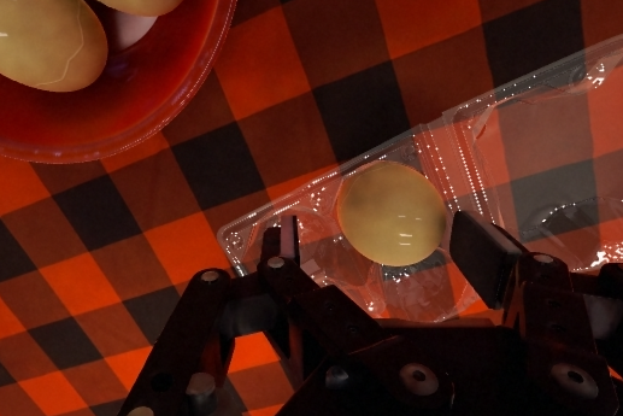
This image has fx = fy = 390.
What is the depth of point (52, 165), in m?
0.22
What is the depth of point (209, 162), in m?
0.21
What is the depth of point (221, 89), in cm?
19.7
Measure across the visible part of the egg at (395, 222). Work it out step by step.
Real size ≈ 4.6 cm
Edges: (368, 167), (416, 262)
Apparent size = sqrt((416 - 368)^2 + (262 - 167)^2) = 106 px
